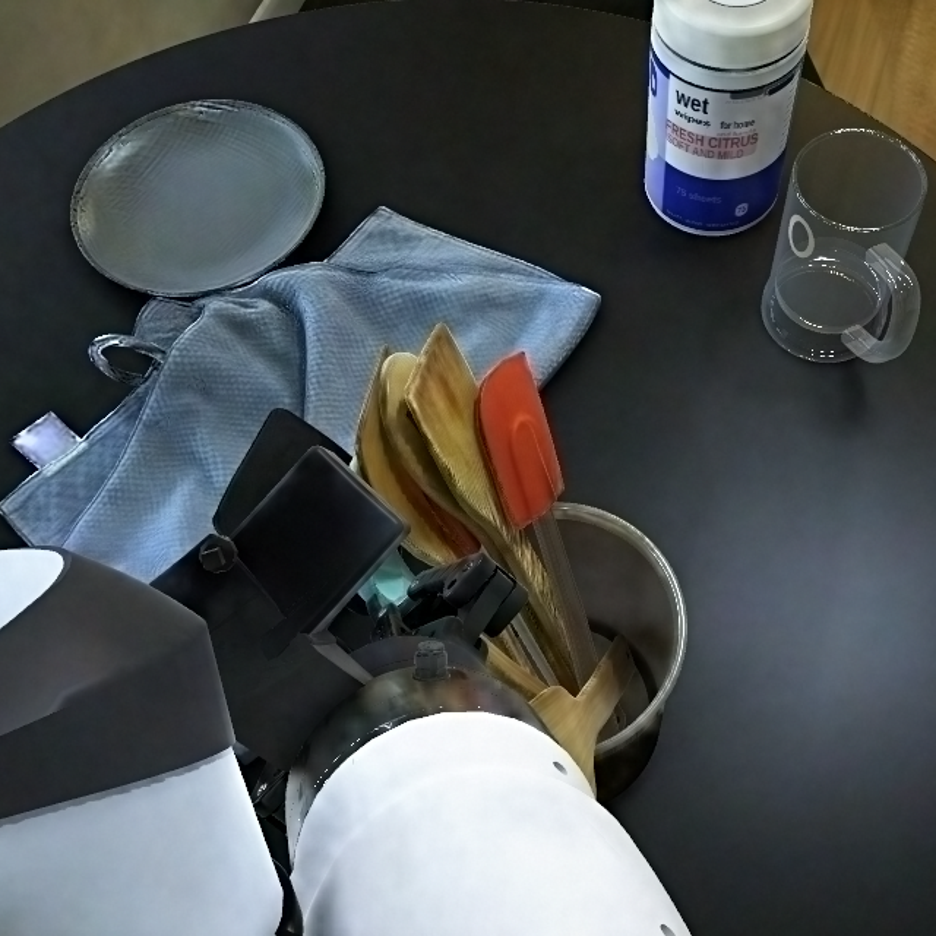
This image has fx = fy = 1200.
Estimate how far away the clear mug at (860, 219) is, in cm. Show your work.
Physical size ≈ 16.9 cm
Opposite edges: (827, 362), (881, 131)
Size in pixels = √((881 - 827)² + (362 - 131)²) = 237 px
Distance = focal length · physical size / size in pixels = 1200 · 16.9 / 237 = 85.6 cm
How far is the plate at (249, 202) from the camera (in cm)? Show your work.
Physical size ≈ 20.0 cm
Opposite edges: (71, 198), (322, 198)
Size in pixels = 322 - 71 = 251 px
Distance = focal length · physical size / size in pixels = 1200 · 20.0 / 251 = 95.6 cm
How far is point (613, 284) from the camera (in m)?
0.929
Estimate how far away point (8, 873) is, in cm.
20.7
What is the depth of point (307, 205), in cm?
95.9
